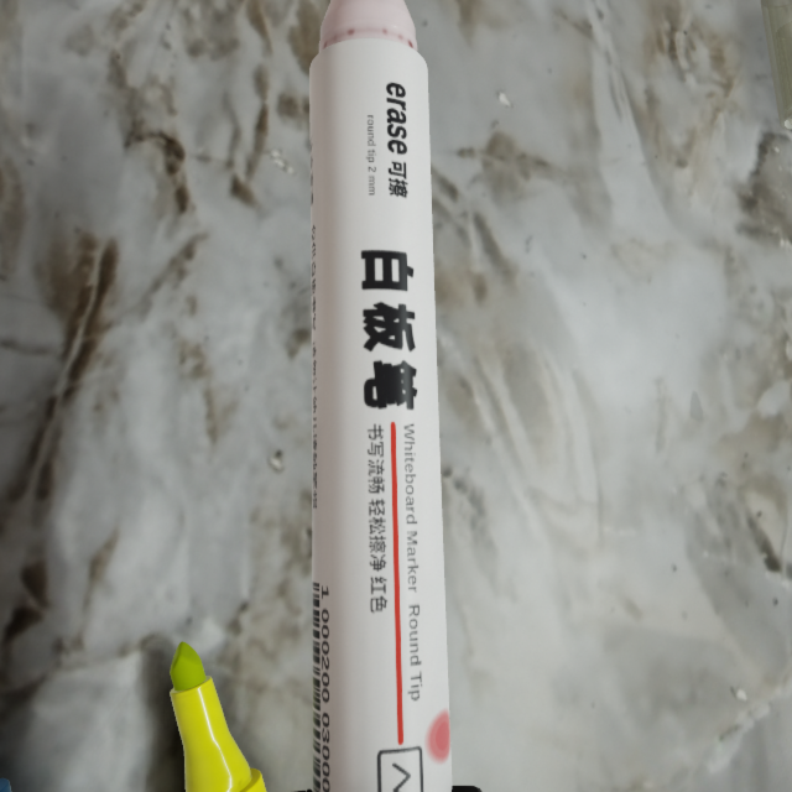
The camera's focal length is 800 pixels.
Prompt: What's the distance between the gripper's fingertips and the yellow pen located at x=198, y=725? A rough figure will do.
Response: The distance separating the yellow pen located at x=198, y=725 from the fingertips is 0.06 m.

